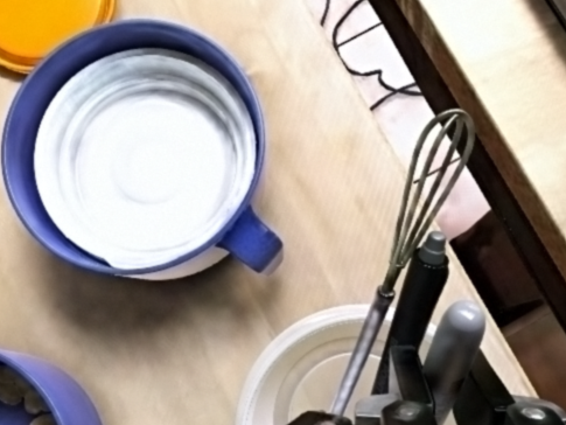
How far would my fingertips travel in a straight line to get to the black pen located at (419, 295)?
2.5 centimetres
Between the blue cup located at (111, 35) and the slim metallic utensil located at (348, 390), which sits closer to the tool tip?
The slim metallic utensil
